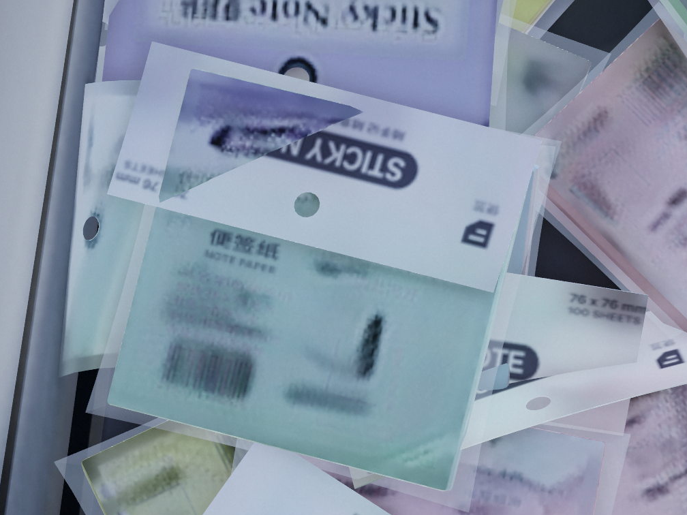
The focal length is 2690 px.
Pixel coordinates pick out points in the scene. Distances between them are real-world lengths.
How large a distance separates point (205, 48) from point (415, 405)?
9.6 centimetres

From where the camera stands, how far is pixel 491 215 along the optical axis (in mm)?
573

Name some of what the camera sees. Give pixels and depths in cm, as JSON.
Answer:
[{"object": "green note pack", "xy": [384, 330], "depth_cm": 58.0}]

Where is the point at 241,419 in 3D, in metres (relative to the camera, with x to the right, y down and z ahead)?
(-0.022, 0.035, 0.583)

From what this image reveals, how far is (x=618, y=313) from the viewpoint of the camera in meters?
0.587

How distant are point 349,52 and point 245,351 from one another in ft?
0.240

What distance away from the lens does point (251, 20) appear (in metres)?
0.608

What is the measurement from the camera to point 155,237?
0.589 meters

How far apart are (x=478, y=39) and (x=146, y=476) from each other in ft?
0.404

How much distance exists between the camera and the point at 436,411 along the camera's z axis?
576 mm

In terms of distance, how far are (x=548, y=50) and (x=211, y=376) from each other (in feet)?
0.365

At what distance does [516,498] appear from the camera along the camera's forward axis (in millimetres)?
590

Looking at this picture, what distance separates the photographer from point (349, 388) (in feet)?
1.902

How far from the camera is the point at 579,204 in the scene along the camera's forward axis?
0.597 meters

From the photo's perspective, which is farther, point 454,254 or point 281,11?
point 281,11

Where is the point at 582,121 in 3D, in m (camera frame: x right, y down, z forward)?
(0.054, -0.031, 0.604)
